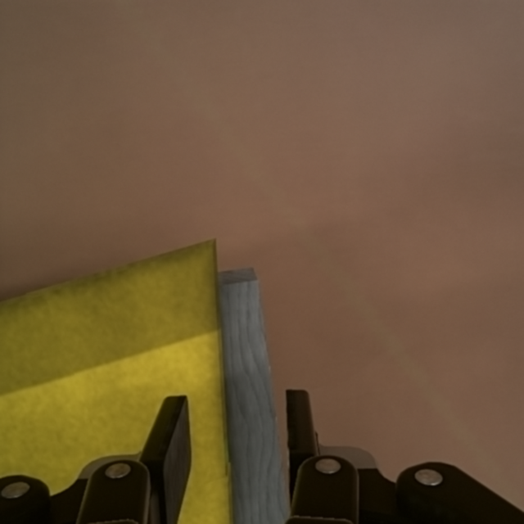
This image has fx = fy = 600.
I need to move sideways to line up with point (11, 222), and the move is 11 centimeters left.
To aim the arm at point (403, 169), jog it 7 centimeters right and 6 centimeters up.
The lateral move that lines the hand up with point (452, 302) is 10 centimeters right.
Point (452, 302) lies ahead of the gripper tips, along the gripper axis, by 13 centimeters.
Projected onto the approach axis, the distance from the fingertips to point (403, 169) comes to 13 centimeters.
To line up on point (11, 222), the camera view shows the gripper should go up.
